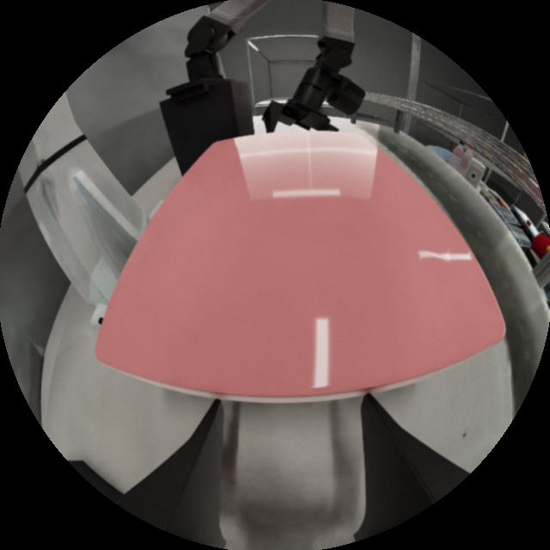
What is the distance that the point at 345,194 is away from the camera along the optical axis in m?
0.111

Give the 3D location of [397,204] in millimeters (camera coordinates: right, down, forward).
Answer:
(81, -47, 103)

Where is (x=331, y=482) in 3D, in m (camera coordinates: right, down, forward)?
(0.047, 0.173, 0.087)

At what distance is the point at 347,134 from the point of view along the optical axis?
0.210 m

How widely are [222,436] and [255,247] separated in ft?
0.322

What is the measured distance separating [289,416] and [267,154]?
0.242 m

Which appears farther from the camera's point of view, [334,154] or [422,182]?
[422,182]

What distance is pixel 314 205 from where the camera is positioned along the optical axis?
106 mm

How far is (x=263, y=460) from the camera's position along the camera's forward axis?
0.346ft

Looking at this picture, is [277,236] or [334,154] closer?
[277,236]

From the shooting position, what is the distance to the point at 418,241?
83 mm

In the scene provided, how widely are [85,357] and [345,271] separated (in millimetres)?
317

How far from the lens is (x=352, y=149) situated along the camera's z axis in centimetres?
16.8

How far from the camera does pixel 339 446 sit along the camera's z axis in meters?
0.108

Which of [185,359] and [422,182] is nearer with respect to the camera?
[185,359]

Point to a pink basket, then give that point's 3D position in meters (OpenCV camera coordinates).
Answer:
(391,275), at (0.051, 0.000, 0.073)

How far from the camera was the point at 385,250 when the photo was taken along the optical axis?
0.082 m

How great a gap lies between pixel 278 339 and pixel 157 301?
0.192ft
